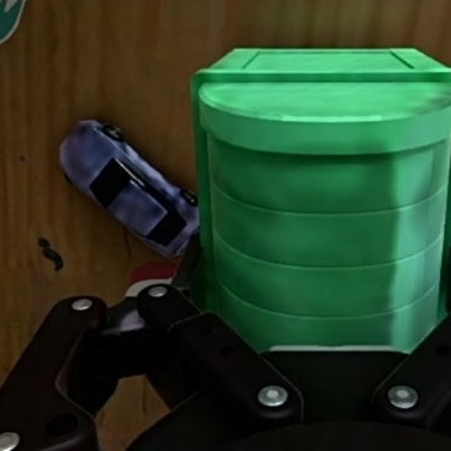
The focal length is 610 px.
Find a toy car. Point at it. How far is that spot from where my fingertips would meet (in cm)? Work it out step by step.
Where the fingertips would meet: pixel (325, 246), depth: about 21.7 cm
Toy car: pixel (170, 228), depth: about 29.4 cm
Forward = object depth - fingertip depth = 29.4 - 21.7 = 7.7 cm
Right of the fingertips: about -7.3 cm
Down from the fingertips: about -0.4 cm
Total distance = sqrt(forward^2 + right^2 + down^2) = sqrt(7.7^2 + (-7.3)^2 + (-0.4)^2) = 10.6 cm
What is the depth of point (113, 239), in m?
0.32
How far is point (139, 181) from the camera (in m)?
0.28
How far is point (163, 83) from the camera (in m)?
0.28
